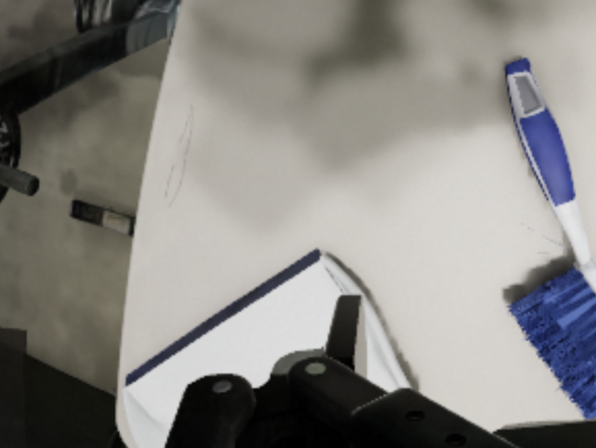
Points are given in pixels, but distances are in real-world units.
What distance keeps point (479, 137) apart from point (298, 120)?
13.0 centimetres

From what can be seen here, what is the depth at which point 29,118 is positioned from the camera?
4.923ft

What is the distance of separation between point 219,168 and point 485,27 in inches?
8.64

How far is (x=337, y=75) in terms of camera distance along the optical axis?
0.40m

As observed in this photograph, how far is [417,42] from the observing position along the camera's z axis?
377mm

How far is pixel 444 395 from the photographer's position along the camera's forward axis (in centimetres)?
41.9

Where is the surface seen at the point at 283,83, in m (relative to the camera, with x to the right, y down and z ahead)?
(-0.012, -0.102, 0.408)

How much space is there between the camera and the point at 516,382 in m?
0.40

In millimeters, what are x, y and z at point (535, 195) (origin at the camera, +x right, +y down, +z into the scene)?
(164, -22, 374)

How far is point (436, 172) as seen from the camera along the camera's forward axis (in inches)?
15.36

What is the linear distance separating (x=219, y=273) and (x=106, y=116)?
3.686 ft

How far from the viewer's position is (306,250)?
0.43m

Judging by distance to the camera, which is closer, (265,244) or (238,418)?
(238,418)

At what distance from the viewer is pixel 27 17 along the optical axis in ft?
4.75

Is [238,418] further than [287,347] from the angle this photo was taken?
No

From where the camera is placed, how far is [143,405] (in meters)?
0.48

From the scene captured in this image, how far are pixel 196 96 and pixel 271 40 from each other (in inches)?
2.80

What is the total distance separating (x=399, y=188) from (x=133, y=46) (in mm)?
688

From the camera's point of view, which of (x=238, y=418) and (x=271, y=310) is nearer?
(x=238, y=418)

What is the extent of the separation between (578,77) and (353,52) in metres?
0.16

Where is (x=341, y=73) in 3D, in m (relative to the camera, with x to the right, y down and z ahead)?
(0.029, -0.107, 0.395)
